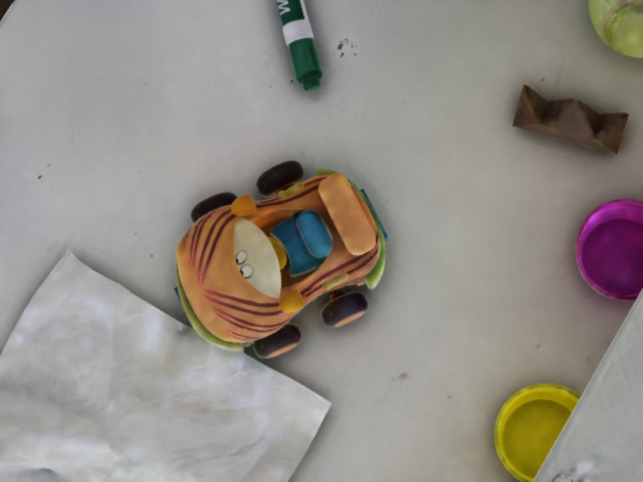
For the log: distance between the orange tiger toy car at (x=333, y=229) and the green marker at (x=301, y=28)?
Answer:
13.3 centimeters
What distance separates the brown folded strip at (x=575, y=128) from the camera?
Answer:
107.2 centimeters
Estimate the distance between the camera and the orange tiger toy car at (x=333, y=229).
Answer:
103.6 centimeters
